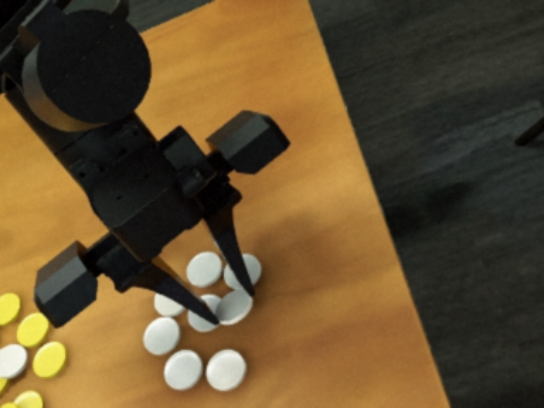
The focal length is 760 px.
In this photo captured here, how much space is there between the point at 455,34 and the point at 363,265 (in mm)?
1208

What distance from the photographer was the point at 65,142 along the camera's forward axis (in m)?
0.450

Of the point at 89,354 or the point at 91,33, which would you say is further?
the point at 89,354

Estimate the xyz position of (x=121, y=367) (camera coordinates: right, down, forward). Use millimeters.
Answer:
(-109, 119, 549)

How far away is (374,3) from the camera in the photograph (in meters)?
1.753

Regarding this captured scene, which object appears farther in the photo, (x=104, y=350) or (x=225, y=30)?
(x=225, y=30)

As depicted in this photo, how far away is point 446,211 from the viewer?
1399mm

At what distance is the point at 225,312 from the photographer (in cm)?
52.0

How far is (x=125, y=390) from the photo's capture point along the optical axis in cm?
53.8

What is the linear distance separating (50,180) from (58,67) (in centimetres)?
33.0

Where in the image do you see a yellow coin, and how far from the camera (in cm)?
[51,366], 56.5 cm

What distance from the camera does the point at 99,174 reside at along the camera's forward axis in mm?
450

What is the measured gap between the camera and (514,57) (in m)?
1.537

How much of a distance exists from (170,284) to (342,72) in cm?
124.6

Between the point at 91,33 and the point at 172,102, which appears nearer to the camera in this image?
the point at 91,33

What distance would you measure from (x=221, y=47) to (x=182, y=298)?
0.948 feet

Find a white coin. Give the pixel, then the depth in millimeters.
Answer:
[233,308], 520 millimeters

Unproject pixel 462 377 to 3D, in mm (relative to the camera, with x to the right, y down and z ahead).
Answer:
(305, 278, 1227)

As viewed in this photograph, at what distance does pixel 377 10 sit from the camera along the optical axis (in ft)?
5.701
